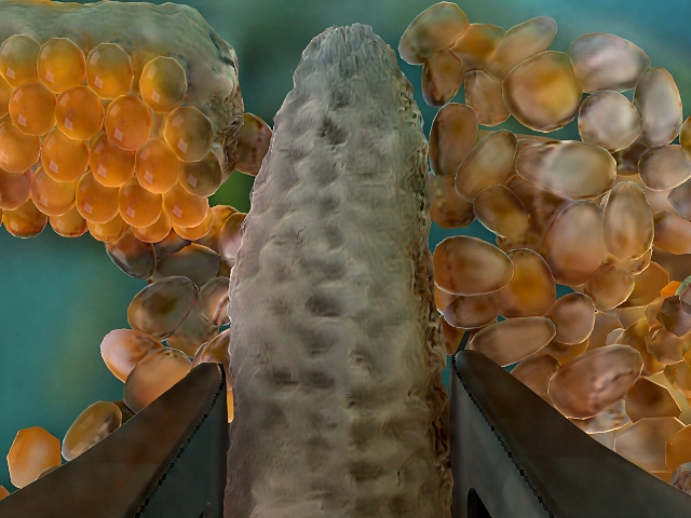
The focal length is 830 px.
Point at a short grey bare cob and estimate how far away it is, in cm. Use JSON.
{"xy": [321, 276], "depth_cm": 9.6}
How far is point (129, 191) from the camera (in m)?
0.102
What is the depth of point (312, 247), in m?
0.096
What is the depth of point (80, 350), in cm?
12.3
